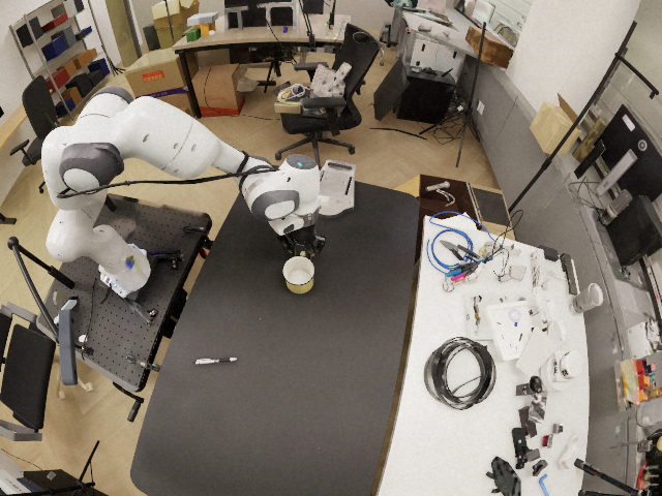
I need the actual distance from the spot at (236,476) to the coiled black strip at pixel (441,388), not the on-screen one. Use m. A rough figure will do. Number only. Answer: 0.63
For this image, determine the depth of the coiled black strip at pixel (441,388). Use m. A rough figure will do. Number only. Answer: 0.71
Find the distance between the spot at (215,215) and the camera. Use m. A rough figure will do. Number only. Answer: 1.93
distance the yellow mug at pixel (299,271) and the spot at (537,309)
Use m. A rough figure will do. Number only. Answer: 0.83
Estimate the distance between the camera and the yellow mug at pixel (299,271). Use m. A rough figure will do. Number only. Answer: 0.93
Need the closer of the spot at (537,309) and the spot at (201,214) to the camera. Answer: spot at (537,309)
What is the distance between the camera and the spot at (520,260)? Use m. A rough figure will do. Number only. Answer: 1.02
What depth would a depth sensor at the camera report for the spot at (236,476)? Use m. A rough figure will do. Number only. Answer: 0.60
